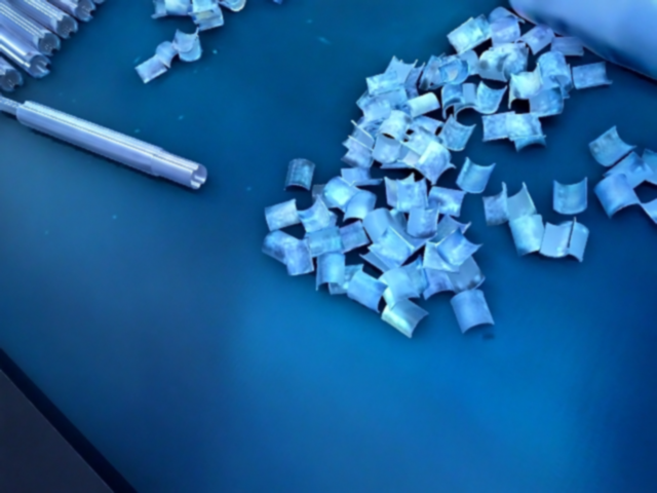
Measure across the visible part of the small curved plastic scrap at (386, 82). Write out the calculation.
Physical size ≈ 1.2 cm
Endpoints: (368, 87), (398, 80)
Size in the image = √((398 - 368)² + (87 - 80)²) = 31 px
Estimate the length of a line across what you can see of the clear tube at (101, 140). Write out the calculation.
Physical size ≈ 1.2 cm
Endpoints: (97, 152), (106, 128)
Size in the image = √((106 - 97)² + (152 - 128)²) = 26 px
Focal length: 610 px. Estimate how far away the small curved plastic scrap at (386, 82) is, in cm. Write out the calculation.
Distance = focal length · physical size / size in the image = 610 · 1.2 / 31 = 23.6 cm
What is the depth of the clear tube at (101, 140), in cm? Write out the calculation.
Distance = focal length · physical size / size in the image = 610 · 1.2 / 26 = 28.2 cm
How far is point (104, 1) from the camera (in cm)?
34.3
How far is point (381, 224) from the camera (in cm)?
22.2
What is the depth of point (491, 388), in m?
0.193
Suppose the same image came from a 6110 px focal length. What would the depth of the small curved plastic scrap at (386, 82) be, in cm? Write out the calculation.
Distance = focal length · physical size / size in the image = 6110 · 1.2 / 31 = 236.5 cm
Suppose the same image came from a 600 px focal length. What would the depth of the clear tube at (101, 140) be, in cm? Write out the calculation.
Distance = focal length · physical size / size in the image = 600 · 1.2 / 26 = 27.7 cm
